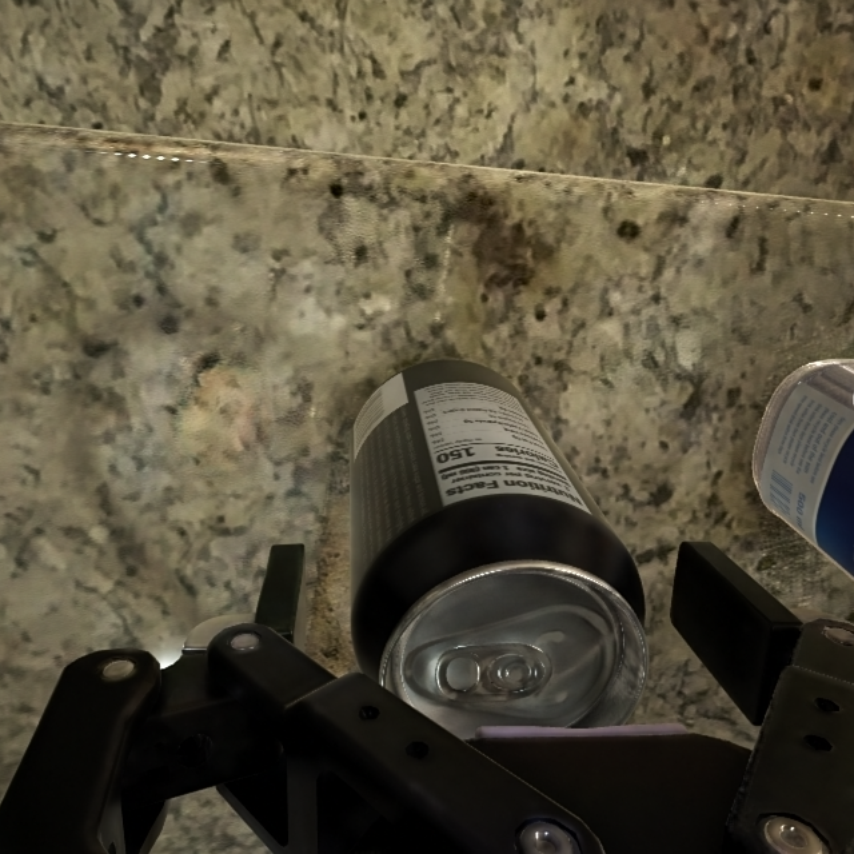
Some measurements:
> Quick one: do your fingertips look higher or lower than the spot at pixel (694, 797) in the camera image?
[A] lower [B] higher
[B] higher
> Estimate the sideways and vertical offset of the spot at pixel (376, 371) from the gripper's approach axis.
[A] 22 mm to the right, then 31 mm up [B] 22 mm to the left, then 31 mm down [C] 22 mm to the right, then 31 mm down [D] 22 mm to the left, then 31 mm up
[D] 22 mm to the left, then 31 mm up
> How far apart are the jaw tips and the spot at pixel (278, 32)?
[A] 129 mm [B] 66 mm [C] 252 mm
[C] 252 mm
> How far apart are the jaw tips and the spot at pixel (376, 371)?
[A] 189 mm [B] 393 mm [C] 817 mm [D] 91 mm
[D] 91 mm
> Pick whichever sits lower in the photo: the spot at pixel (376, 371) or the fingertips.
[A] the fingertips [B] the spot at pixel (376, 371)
[A] the fingertips
